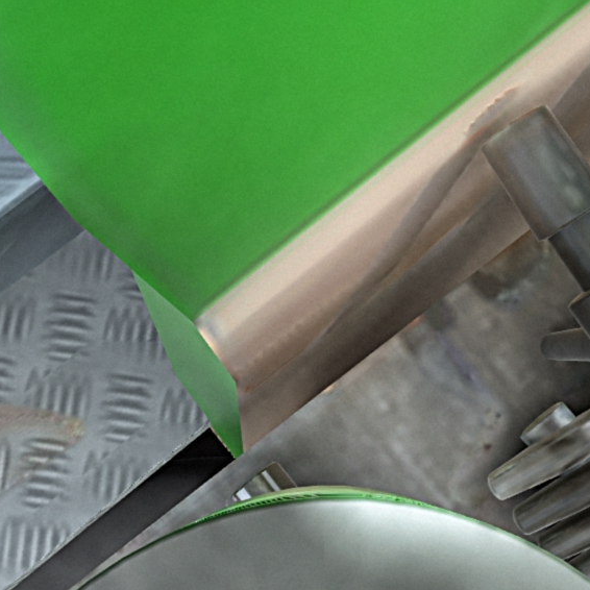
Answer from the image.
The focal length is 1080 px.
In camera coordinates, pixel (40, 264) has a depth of 58.0 cm.
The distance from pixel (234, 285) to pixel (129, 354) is 37.6 cm.
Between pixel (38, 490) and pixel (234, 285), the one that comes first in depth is pixel (234, 285).
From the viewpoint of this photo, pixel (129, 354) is 56.7 cm away.
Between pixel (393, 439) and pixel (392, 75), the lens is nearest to pixel (392, 75).
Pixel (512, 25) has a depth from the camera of 18.5 cm.
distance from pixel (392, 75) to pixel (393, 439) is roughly 13.0 cm
